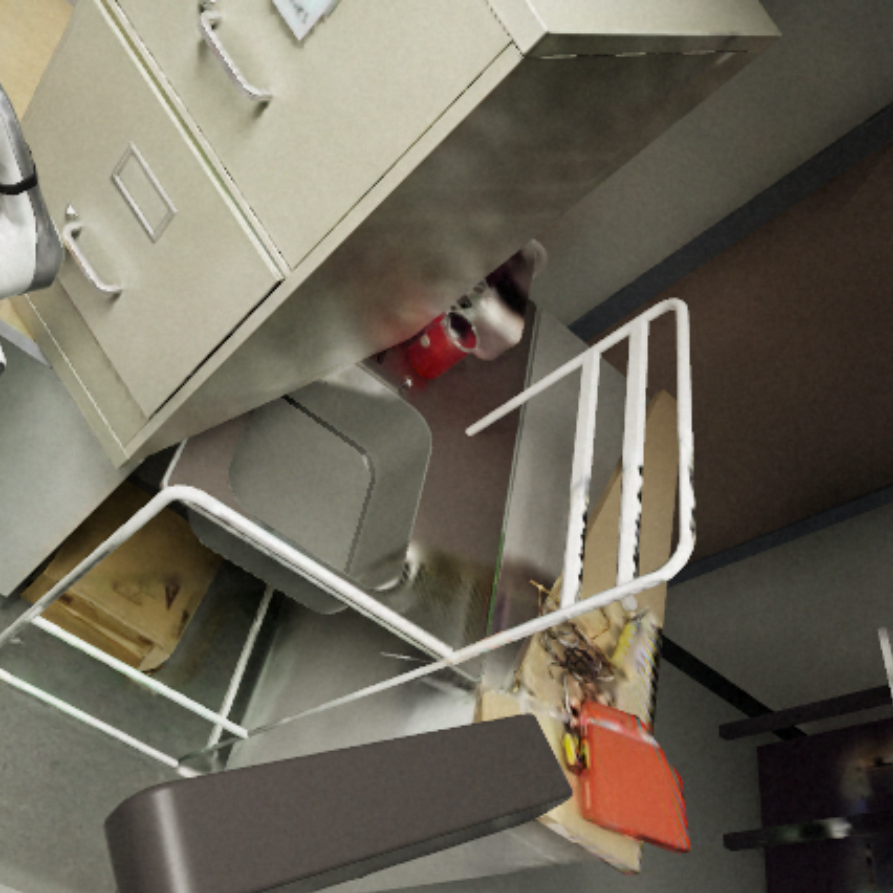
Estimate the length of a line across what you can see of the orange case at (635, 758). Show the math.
True size ≈ 20.2 cm
Edge pixels: (635, 715), (635, 837)
Size in the image = 837 - 715 = 122 px
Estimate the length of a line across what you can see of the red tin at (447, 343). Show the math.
True size ≈ 13.9 cm
Edge pixels: (415, 370), (473, 323)
Size in the image = √((473 - 415)² + (370 - 323)²) = 75 px
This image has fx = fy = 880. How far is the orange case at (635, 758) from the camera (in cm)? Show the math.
Distance = focal length × true size / size in the image = 880 × 20.2 / 122 = 145.7 cm
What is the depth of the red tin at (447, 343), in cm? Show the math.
Distance = focal length × true size / size in the image = 880 × 13.9 / 75 = 163.1 cm
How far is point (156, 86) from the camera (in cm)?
87.5
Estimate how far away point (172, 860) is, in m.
0.22
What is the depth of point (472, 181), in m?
0.89
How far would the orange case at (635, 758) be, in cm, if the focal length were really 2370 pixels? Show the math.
Distance = focal length × true size / size in the image = 2370 × 20.2 / 122 = 392.4 cm
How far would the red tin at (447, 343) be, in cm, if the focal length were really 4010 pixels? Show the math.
Distance = focal length × true size / size in the image = 4010 × 13.9 / 75 = 743.2 cm
